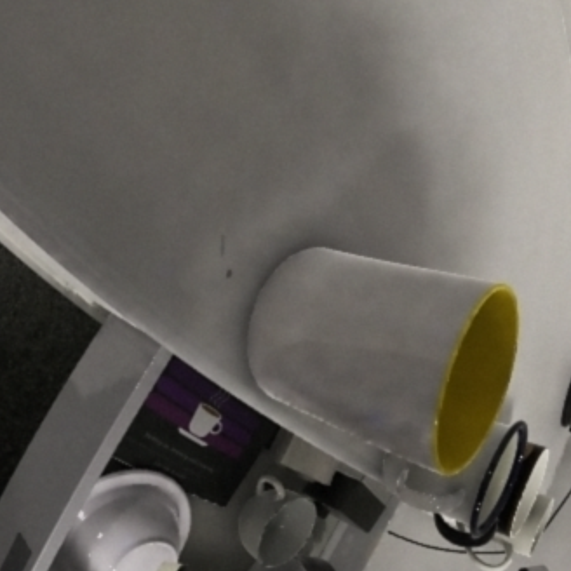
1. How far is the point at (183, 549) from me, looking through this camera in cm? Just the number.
49.0
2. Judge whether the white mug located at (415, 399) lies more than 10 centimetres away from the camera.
yes
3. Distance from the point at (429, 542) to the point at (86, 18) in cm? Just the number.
140.2
